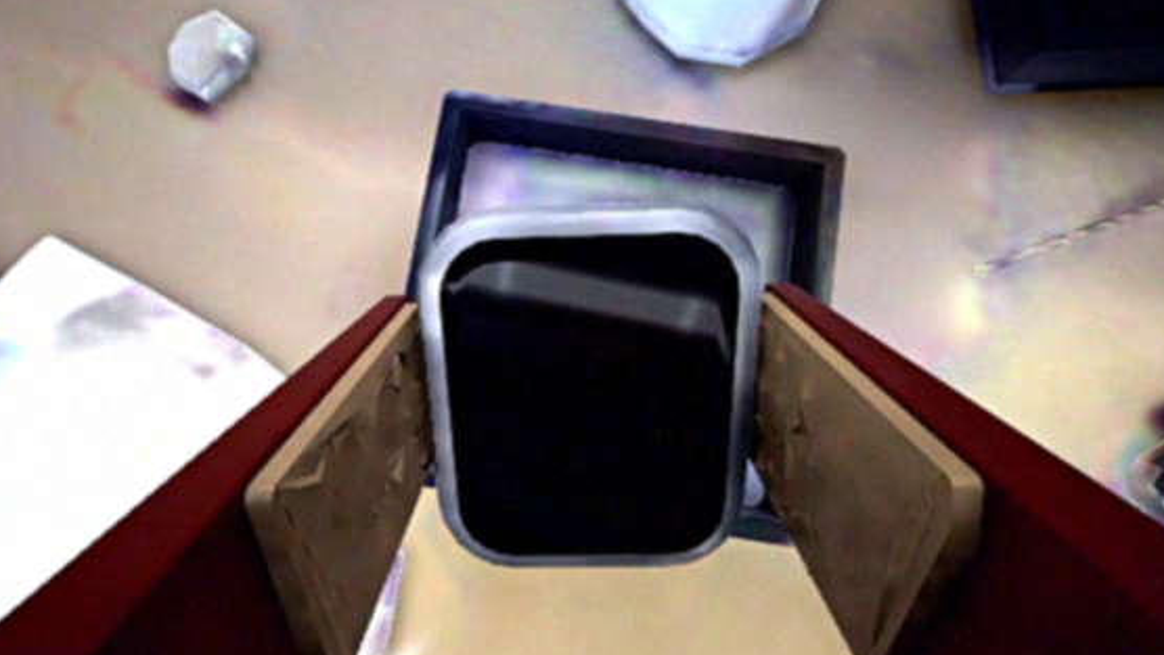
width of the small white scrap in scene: 3 centimetres.
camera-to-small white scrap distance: 19 centimetres.
